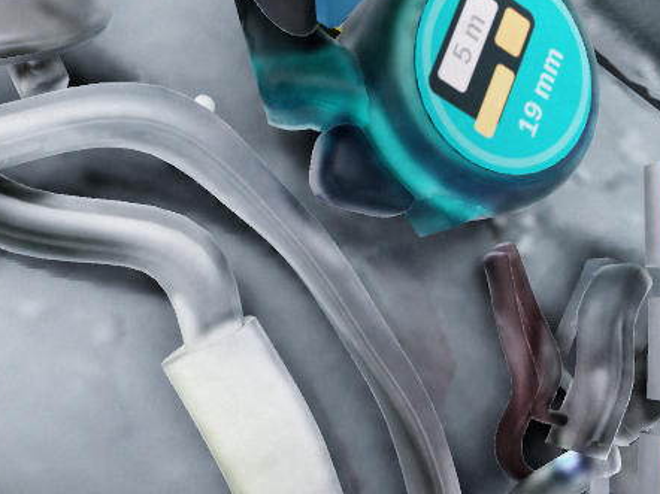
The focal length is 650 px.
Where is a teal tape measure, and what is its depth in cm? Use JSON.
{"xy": [460, 35], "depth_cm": 13.4}
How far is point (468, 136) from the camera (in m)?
0.134
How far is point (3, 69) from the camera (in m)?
0.134
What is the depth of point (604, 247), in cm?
20.7
